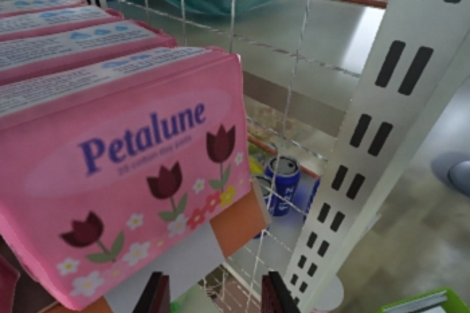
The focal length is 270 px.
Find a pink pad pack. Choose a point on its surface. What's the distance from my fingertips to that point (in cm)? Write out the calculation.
Where the fingertips would meet: pixel (215, 296), depth ≈ 12.3 cm
Pink pad pack: pixel (138, 167), depth ≈ 12.0 cm
Ahead = object depth − fingertip depth = 12.0 − 12.3 = -0.3 cm
Right of the fingertips ≈ -3.4 cm
Down from the fingertips ≈ -5.9 cm
Straight-line distance = √(ahead² + right² + down²) = √((-0.3)² + (-3.4)² + (-5.9)²) = 6.8 cm
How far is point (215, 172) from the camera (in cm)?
15.4
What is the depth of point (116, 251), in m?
0.129
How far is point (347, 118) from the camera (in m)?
0.139
